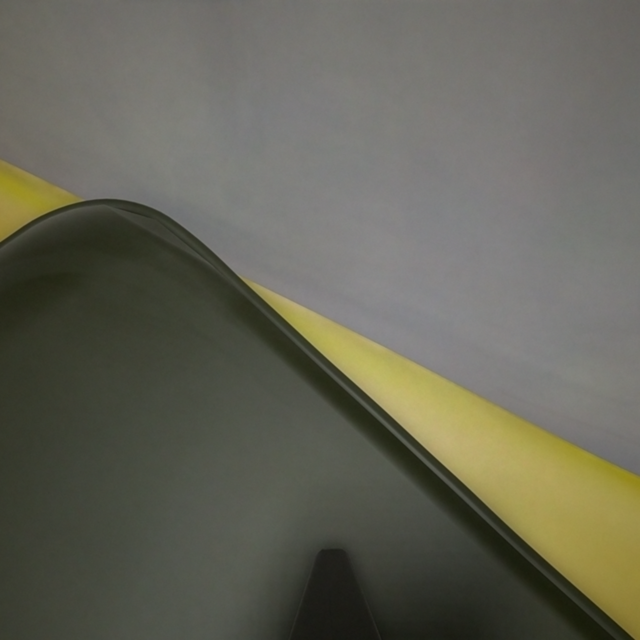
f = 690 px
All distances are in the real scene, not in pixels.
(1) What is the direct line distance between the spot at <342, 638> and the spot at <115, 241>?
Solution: 9.6 centimeters
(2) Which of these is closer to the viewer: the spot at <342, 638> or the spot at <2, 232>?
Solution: The spot at <342, 638>
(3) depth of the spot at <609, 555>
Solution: 15.2 centimeters
